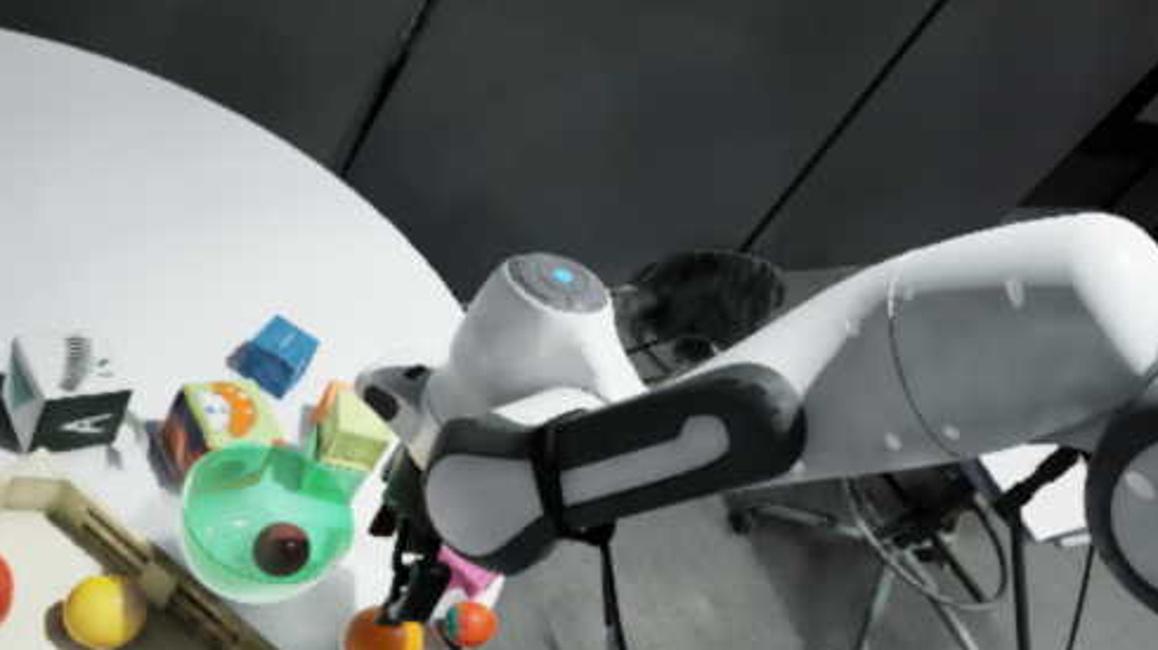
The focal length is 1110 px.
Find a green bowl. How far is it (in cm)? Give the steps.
Pixel: (303, 490)
Edge pixels: (179, 522), (353, 522)
Size in the image = 353 − 179 = 174 px
Physical size ≈ 15.5 cm
Distance = focal length × physical size ÷ size in the image = 1110 × 15.5 ÷ 174 = 98.9 cm
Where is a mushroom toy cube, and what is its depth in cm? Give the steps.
Pixel: (218, 421)
Edge pixels: (160, 446), (264, 400)
Size in the image = √((264 − 160)² + (446 − 400)²) = 114 px
Physical size ≈ 10.6 cm
Distance = focal length × physical size ÷ size in the image = 1110 × 10.6 ÷ 114 = 103.2 cm
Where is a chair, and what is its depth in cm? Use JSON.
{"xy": [920, 514], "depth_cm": 257.0}
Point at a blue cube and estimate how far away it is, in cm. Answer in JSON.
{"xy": [272, 346], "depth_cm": 115.1}
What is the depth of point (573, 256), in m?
2.737
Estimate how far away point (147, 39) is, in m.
1.614
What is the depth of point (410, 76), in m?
1.910
